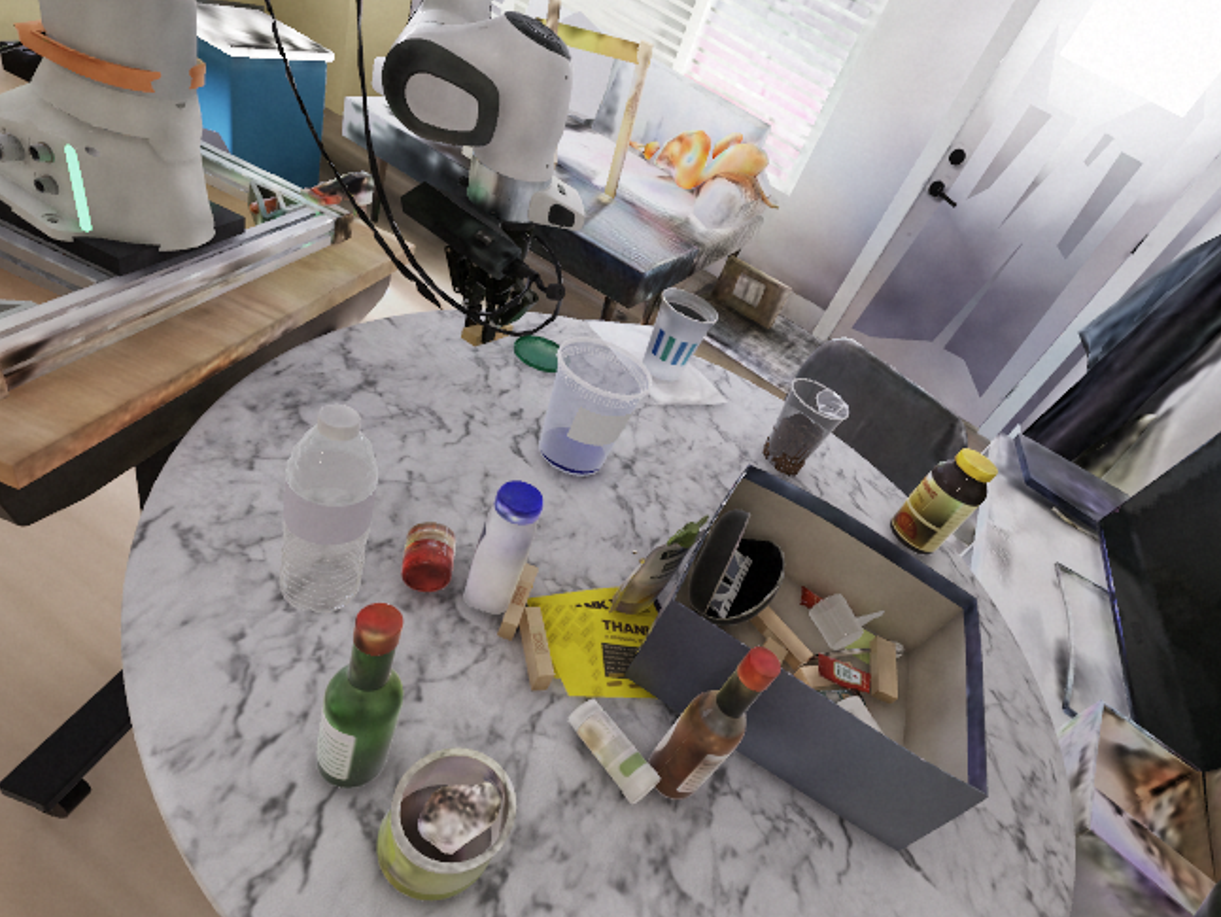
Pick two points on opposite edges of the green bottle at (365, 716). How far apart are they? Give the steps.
Physical span ≈ 4.7 cm
Edges: (321, 711), (396, 721)
Span in pixels = √((396 − 321)² + (721 − 711)²) = 76 px
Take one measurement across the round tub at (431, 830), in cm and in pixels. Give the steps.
Physical span ≈ 7.6 cm
Edges: (395, 791), (492, 856)
Span in pixels = √((492 − 395)² + (856 − 791)²) = 117 px
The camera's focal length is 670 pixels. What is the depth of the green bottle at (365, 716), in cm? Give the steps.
Distance from the camera = focal length × physical span / span in pixels = 670 × 4.7 / 76 = 41.4 cm
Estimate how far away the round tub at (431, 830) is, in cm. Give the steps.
Distance from the camera = focal length × physical span / span in pixels = 670 × 7.6 / 117 = 43.5 cm
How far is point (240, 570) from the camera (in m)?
0.58
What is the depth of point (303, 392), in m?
0.76
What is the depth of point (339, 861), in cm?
45.1
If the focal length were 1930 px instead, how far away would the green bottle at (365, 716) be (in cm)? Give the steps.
Distance from the camera = focal length × physical span / span in pixels = 1930 × 4.7 / 76 = 119.4 cm
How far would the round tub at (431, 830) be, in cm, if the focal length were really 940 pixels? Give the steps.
Distance from the camera = focal length × physical span / span in pixels = 940 × 7.6 / 117 = 61.1 cm
